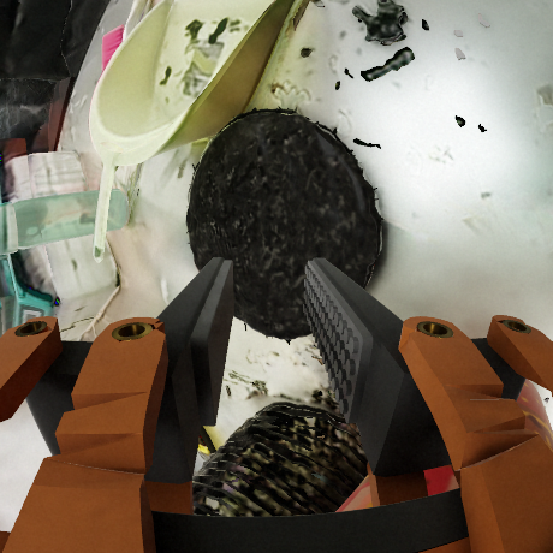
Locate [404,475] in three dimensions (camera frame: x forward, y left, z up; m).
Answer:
(0.045, -0.024, -0.035)

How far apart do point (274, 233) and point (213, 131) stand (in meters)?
0.122

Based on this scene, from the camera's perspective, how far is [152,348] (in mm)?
36

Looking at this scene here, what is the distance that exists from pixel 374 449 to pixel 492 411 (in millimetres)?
29

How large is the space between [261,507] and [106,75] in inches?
19.08

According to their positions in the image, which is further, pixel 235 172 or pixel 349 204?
pixel 235 172

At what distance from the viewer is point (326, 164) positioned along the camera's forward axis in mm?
228

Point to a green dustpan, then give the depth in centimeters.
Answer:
(215, 77), 22.0 centimeters

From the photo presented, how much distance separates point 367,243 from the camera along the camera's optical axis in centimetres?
22.4

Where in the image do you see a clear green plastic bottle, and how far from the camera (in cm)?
(37, 226), 31.7 cm

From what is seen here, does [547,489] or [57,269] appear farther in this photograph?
[57,269]

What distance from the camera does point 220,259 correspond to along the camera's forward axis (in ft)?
0.352

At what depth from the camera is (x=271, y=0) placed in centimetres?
23.0

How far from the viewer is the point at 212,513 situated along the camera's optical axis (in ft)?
0.597

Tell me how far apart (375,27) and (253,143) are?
150 millimetres

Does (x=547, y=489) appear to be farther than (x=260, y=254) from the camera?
No

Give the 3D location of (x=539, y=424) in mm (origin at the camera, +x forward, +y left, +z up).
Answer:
(124, -158, -81)

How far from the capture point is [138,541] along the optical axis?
0.040 feet

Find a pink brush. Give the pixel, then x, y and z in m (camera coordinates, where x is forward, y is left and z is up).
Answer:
(111,46), at (0.344, 0.244, 0.363)

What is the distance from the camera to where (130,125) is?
31.6 cm
